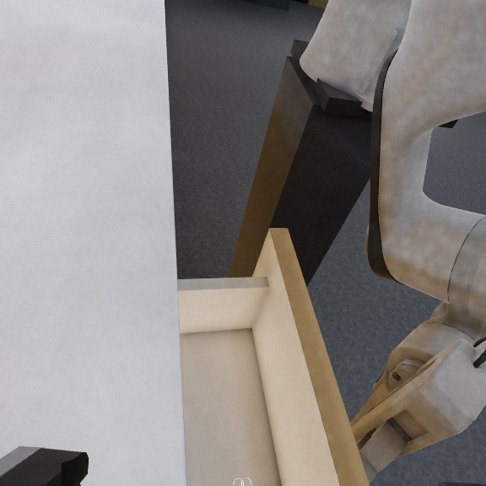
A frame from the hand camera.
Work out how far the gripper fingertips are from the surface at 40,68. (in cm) 41cm
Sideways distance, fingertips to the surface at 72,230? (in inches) 5in left
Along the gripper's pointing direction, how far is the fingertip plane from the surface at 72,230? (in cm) 14cm
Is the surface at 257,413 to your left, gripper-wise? yep
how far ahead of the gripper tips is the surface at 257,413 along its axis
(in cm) 26cm
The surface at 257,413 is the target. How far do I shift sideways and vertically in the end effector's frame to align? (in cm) 1cm left, then 8cm down
